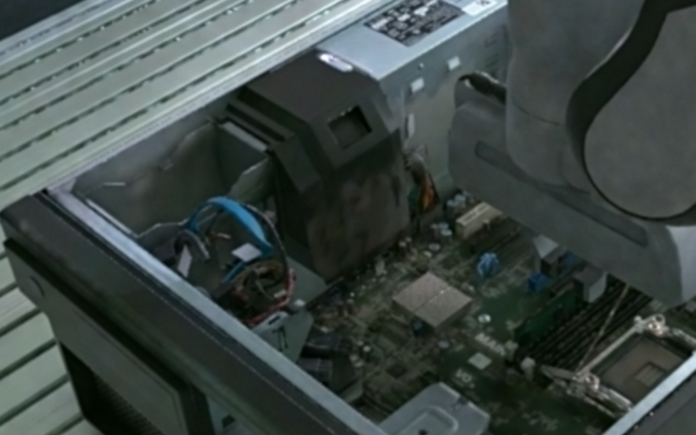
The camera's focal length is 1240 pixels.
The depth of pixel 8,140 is 117 centimeters.
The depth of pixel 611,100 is 60 centimeters.
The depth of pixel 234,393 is 66 centimeters.
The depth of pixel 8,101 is 122 centimeters.
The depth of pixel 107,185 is 84 centimeters.
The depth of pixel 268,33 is 127 centimeters.
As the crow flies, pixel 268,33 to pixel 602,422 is 61 centimeters.
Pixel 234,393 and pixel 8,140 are 59 centimeters apart.
